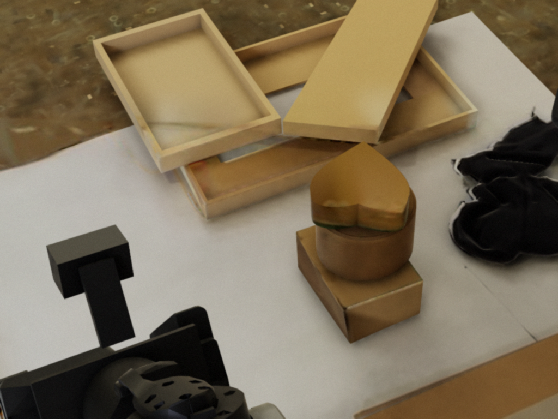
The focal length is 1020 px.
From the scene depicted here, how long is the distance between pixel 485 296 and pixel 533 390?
0.106 meters

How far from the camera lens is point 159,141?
39.06 inches

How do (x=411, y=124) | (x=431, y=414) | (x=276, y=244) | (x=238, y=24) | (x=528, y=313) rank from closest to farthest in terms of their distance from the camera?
(x=431, y=414)
(x=528, y=313)
(x=276, y=244)
(x=411, y=124)
(x=238, y=24)

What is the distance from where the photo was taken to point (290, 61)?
109.8 cm

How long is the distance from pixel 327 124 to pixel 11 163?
1.046 feet

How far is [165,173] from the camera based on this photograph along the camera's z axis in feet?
3.267

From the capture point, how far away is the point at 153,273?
0.911 meters

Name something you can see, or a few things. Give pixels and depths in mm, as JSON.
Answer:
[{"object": "long rectangular slab", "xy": [379, 59], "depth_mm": 1038}, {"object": "heart shaped box", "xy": [367, 220], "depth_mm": 792}, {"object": "black rag", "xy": [503, 168], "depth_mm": 955}, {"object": "round brown container", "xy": [340, 247], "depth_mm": 807}]

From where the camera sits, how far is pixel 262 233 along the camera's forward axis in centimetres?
93.8

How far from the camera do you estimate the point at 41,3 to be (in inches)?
47.20

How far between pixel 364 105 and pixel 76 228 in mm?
301

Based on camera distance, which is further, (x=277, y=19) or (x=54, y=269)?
(x=277, y=19)

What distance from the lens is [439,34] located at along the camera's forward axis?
1.126 metres

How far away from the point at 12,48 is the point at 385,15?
1.370 ft

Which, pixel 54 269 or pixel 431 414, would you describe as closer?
pixel 54 269

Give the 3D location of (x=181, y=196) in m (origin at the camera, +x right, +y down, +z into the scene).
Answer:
(-0.093, -0.013, 0.974)

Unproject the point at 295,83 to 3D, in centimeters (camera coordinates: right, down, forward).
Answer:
(1.7, -13.3, 107.3)

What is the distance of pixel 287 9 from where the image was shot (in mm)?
1171
